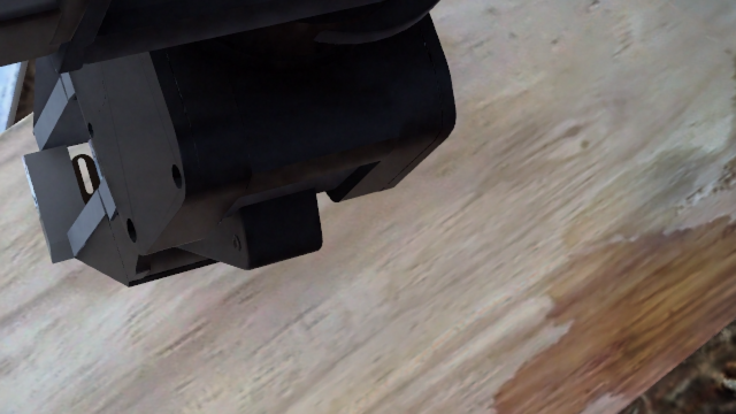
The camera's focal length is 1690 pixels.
greater camera distance (the spot at (182, 98), the spot at (521, 45)) = the spot at (521, 45)
the spot at (566, 407) camera range = 0.484 meters
lens-to-spot at (689, 215) distance = 0.504 meters
the spot at (445, 194) range from camera = 0.495 meters
